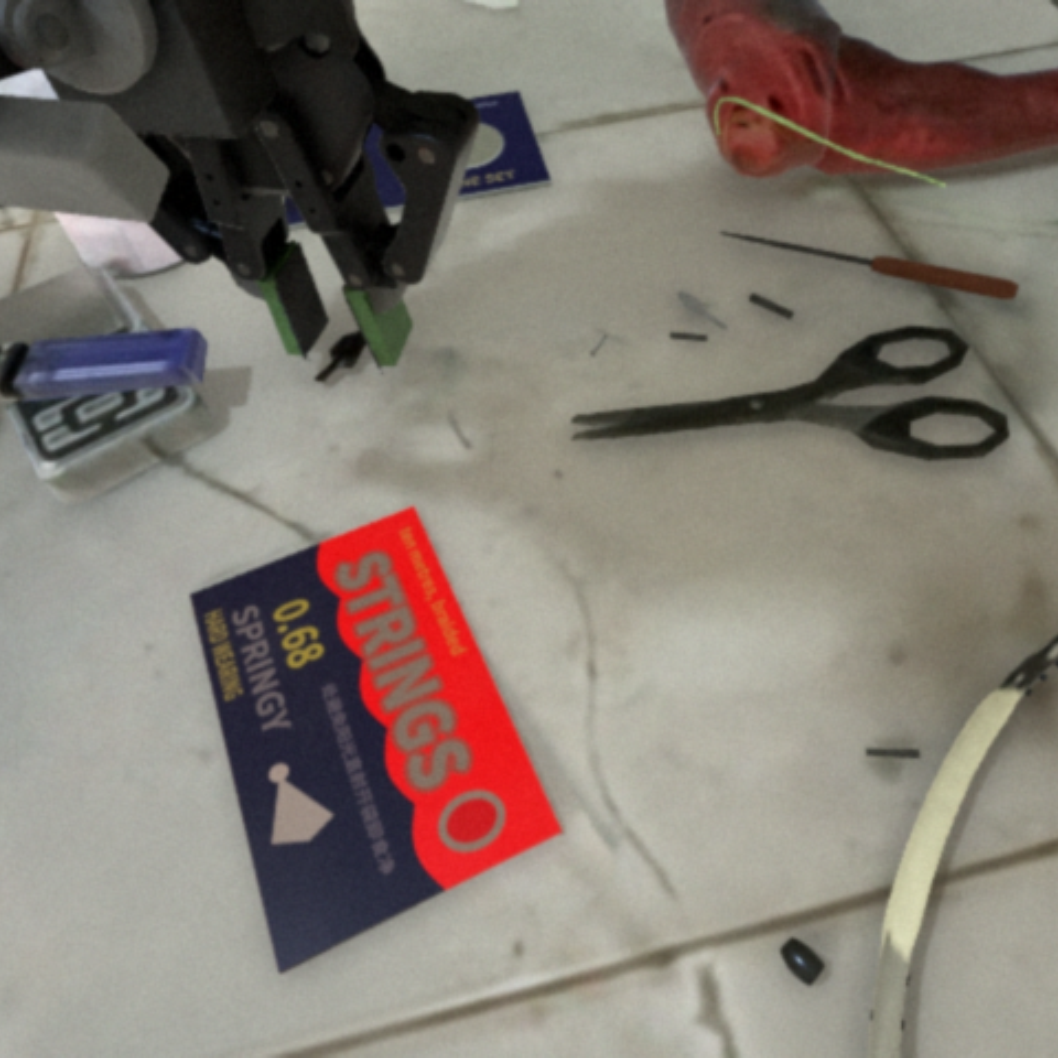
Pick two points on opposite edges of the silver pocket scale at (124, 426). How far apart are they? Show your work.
Actual span ≈ 3.7 cm
Opposite edges: (107, 392), (115, 484)
Span in pixels = √((115 - 107)² + (484 - 392)²) = 92 px
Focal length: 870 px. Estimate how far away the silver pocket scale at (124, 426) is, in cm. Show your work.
Depth = focal length × actual span / span in pixels = 870 × 3.7 / 92 = 35.0 cm
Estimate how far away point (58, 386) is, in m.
0.33
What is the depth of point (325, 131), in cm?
26.3
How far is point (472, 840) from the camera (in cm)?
24.2
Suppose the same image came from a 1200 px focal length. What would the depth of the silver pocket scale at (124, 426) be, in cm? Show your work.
Depth = focal length × actual span / span in pixels = 1200 × 3.7 / 92 = 48.3 cm
